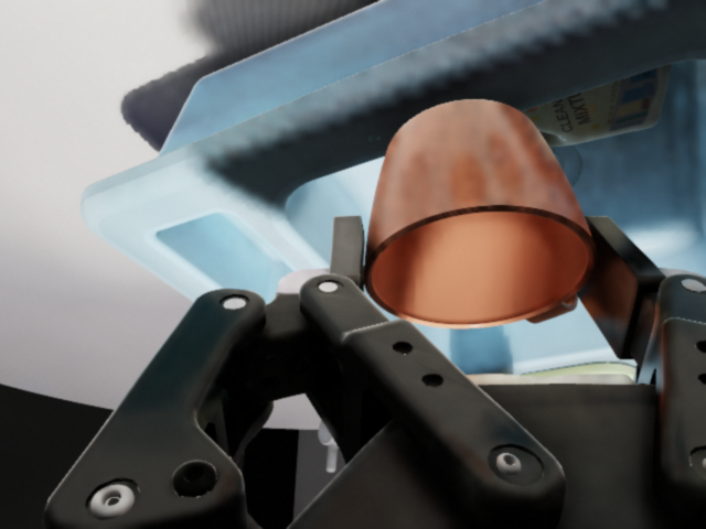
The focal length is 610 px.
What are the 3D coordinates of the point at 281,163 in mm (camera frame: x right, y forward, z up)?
(-25, 215, 36)

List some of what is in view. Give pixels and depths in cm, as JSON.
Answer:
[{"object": "orange cup", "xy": [474, 261], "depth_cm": 18.7}]

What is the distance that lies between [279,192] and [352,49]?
0.067m

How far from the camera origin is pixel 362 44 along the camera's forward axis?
241 millimetres

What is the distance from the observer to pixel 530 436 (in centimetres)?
7.8

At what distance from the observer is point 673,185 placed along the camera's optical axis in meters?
0.311

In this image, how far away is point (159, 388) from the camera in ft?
0.306

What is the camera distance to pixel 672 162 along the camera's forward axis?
0.297 meters

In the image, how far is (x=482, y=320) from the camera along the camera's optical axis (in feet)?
0.584

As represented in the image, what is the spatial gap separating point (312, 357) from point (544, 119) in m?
0.160

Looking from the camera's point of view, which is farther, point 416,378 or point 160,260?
point 160,260

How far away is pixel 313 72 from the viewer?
0.805 feet

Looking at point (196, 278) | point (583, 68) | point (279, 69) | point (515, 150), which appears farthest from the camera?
point (196, 278)

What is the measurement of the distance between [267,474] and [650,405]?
1.323 metres

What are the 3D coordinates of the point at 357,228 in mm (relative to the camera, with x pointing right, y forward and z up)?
(1, 153, 9)

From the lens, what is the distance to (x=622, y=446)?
86mm

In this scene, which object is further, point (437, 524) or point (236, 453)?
point (236, 453)

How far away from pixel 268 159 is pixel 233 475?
0.150 meters
